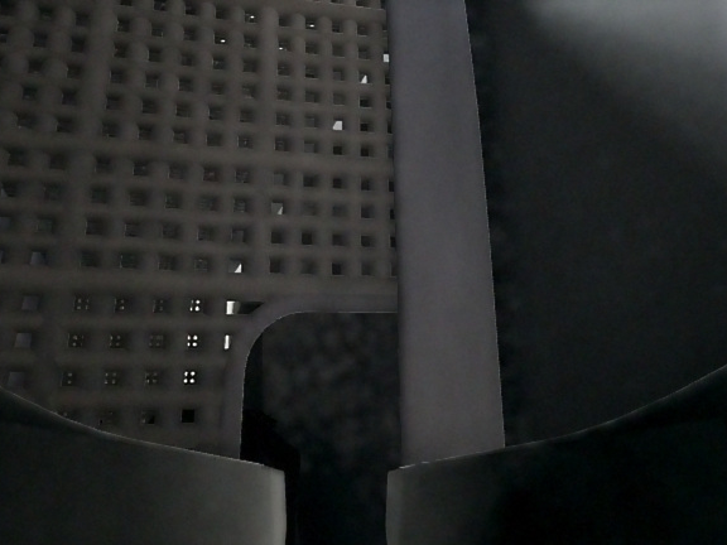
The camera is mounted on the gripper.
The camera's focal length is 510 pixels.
depth of the spot at pixel (547, 153)
Answer in a sentence.
Measured from the camera, the spot at pixel (547, 153) is 8.7 centimetres away.
So how far away from us is the spot at pixel (626, 347) in this picture? Answer in a sentence.
From where the picture was taken, the spot at pixel (626, 347) is about 6.9 centimetres away.
how far the spot at pixel (428, 182) from the spot at pixel (626, 347)
Answer in a sentence.
Measured point to point, the spot at pixel (428, 182) and the spot at pixel (626, 347) are 4.1 centimetres apart.
How far does the spot at pixel (428, 182) lie from the point of view of this shot? Tell me briefly.
The depth of the spot at pixel (428, 182) is 9.1 centimetres.
Distance of the spot at pixel (133, 321) from the lens? Use a full sentence.
The camera's distance to the spot at pixel (133, 321) comes out to 7.0 centimetres.
Report the depth value at the spot at pixel (603, 469). Answer in a sentence.
Judging by eye, the spot at pixel (603, 469) is 2.0 centimetres from the camera.
